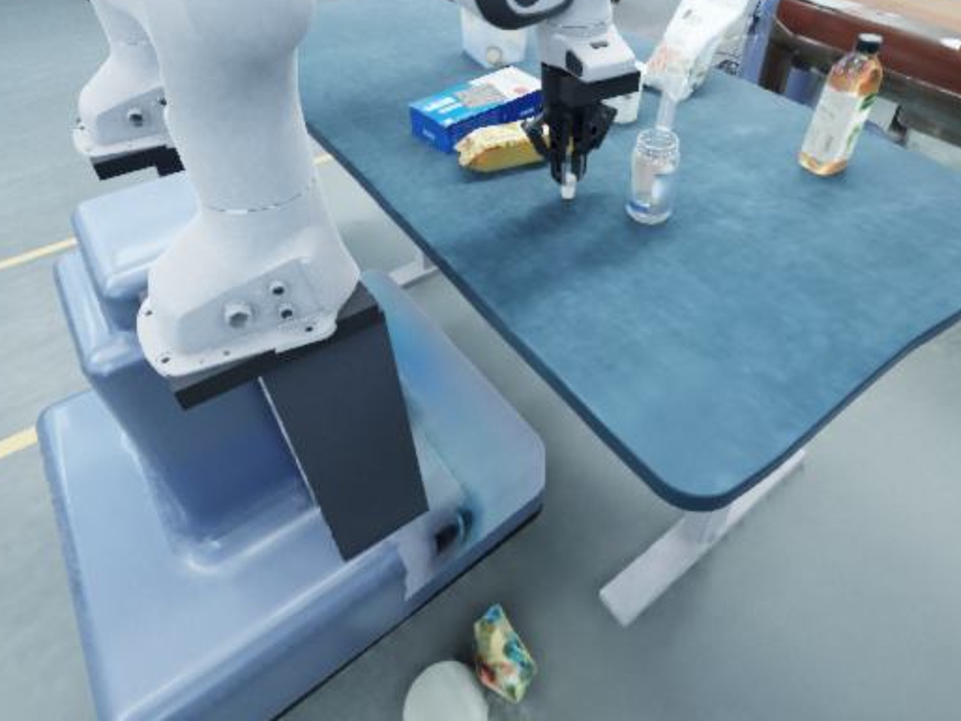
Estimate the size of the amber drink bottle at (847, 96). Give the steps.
Real size ≈ 16.8 cm
Opposite edges: (816, 172), (865, 54)
Size in the image = sqrt((865 - 816)^2 + (172 - 54)^2) = 128 px
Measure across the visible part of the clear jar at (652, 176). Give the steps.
Real size ≈ 5.8 cm
Opposite edges: (629, 173), (676, 180)
Size in the image = sqrt((676 - 629)^2 + (180 - 173)^2) = 48 px
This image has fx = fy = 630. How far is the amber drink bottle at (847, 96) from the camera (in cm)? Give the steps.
Depth = focal length * real size / size in the image = 630 * 16.8 / 128 = 82.7 cm
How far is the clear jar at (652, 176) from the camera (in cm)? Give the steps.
Depth = focal length * real size / size in the image = 630 * 5.8 / 48 = 76.1 cm
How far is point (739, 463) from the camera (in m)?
0.55
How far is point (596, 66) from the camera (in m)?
0.67
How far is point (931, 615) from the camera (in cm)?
115.7
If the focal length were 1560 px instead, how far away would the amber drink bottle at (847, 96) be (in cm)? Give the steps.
Depth = focal length * real size / size in the image = 1560 * 16.8 / 128 = 204.8 cm
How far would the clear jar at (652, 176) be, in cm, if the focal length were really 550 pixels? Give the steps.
Depth = focal length * real size / size in the image = 550 * 5.8 / 48 = 66.5 cm
